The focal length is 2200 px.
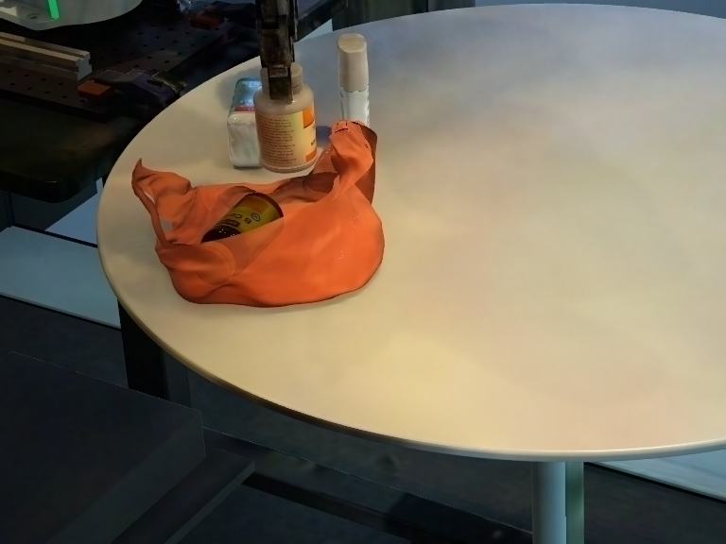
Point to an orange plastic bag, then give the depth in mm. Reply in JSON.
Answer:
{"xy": [268, 272], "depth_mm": 1993}

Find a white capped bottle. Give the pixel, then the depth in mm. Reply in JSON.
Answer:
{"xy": [293, 149], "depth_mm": 2062}

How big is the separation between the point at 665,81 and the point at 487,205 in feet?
1.107

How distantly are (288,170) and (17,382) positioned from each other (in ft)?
4.991

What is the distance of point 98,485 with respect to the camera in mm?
3235

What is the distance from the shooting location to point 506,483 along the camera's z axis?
3.575 meters

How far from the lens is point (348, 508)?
3.356 m

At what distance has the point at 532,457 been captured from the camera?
1804 millimetres

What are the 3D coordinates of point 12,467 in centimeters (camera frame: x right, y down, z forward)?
(-52.4, 29.4, 328.6)

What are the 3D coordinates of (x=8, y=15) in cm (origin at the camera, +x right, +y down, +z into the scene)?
(-41.6, -30.1, 257.4)

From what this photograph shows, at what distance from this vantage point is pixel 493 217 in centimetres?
214.2

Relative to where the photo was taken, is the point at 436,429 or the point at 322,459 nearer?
the point at 436,429

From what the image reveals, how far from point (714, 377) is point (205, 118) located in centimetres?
70.6

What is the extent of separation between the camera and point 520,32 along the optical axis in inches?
98.87

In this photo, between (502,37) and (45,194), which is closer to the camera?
(45,194)

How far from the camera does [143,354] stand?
345.2 cm

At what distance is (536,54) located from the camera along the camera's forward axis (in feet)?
8.070

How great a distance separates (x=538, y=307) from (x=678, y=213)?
22.2cm

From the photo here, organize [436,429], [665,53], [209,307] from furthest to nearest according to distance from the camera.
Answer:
[665,53] > [209,307] > [436,429]
